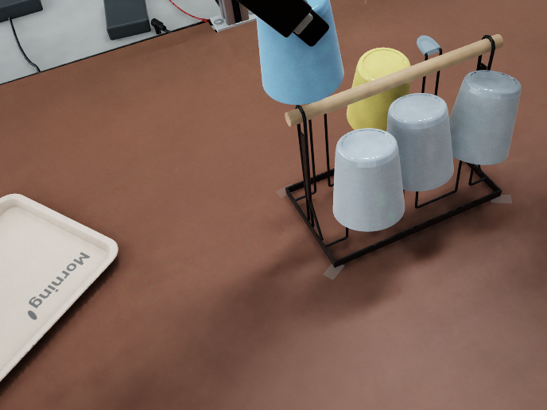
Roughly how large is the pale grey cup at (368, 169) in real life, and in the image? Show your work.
Real span ≈ 10.2 cm
Edges: (368, 128), (368, 231)
Span in the image = 231 - 128 = 103 px
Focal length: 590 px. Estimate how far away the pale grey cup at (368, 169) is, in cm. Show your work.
Depth = focal length · real span / span in the image = 590 · 10.2 / 103 = 58.4 cm
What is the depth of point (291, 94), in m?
0.50
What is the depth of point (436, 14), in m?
0.98
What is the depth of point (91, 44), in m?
1.04
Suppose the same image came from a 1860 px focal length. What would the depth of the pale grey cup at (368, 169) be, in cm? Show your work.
Depth = focal length · real span / span in the image = 1860 · 10.2 / 103 = 184.2 cm
